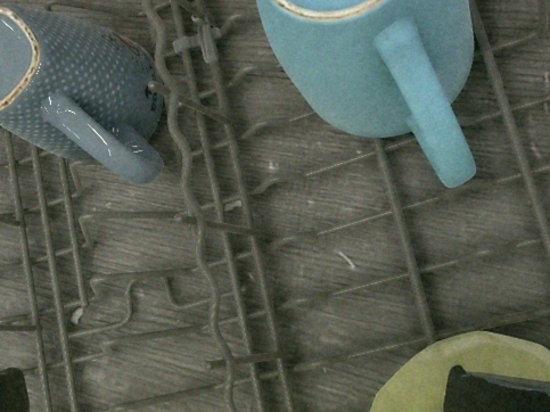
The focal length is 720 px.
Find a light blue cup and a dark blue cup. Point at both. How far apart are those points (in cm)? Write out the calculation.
Light blue cup: at (360, 35), depth ≈ 24.0 cm
Dark blue cup: at (3, 57), depth ≈ 31.1 cm
Difference across the image ≈ 14.3 cm
Depth difference = 31.1 − 24.0 = 7.1 cm
Total distance = √(difference across the image² + depth difference²) = √(14.3² + 7.1²) = 16.0 cm
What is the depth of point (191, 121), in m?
0.381
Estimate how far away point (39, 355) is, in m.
0.379
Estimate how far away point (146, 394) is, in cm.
36.7
